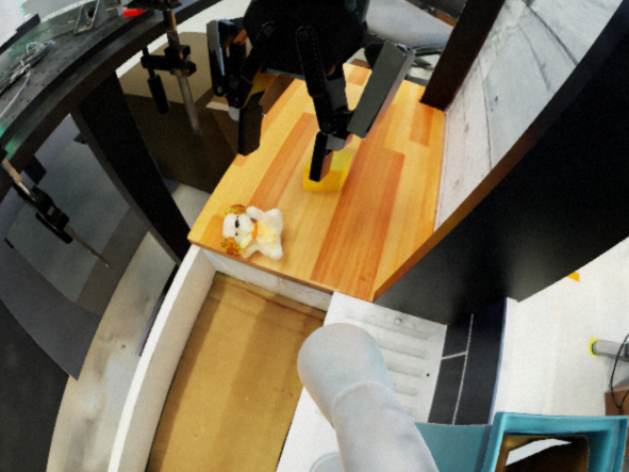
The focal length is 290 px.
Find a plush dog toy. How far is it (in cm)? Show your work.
Pixel: (242, 238)
Edge pixels: (250, 255), (256, 209)
Apparent size = √((256 - 250)² + (255 - 209)²) = 46 px
True size ≈ 4.3 cm
Depth = focal length · true size / apparent size = 290 · 4.3 / 46 = 27.1 cm
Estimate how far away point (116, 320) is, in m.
0.692
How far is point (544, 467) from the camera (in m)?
0.094
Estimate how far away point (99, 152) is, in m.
0.331
